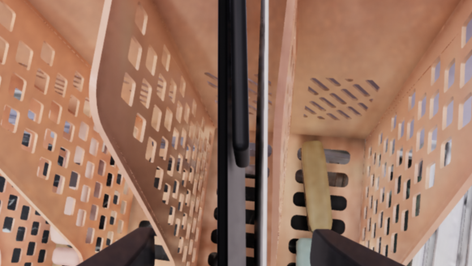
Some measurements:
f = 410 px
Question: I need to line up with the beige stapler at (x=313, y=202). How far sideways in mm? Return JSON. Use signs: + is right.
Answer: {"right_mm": 97}

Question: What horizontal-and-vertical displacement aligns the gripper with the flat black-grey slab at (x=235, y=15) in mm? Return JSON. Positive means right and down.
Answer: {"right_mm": 2, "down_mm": -60}

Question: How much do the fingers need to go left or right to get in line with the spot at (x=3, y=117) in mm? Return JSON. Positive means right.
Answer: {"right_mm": -181}

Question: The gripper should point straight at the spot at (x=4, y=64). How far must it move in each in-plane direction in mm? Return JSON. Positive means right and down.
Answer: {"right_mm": -122, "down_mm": -37}

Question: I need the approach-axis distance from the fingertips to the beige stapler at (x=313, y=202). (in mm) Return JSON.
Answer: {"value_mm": 260}

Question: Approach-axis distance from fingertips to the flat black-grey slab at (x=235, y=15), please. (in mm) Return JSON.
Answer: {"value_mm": 36}

